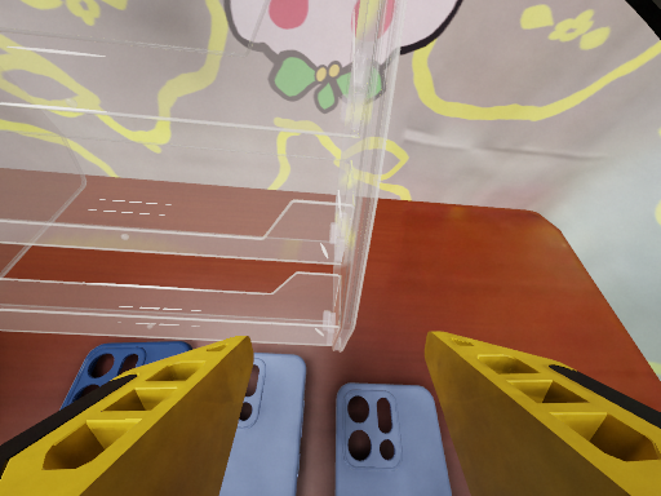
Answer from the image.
Q1. How much further along its pointing direction must the tool tip go to reach the level of the surface at (555, 310)? (in millimetres) Don't use digits.
A1. One hundred sixteen millimetres

Q2. Does reaching the light blue phone case at (409, 460) mean moving the hand left or right?
A2. Right

Q3. How far is the surface at (71, 366) displaced sideways from the gripper fingers? (in millimetres) Don't use digits.
A3. One hundred ninety-nine millimetres to the left

Q4. Is the surface at (94, 370) positioned less than 150 millimetres from the arm's fingertips? Return a boolean.
A4. False

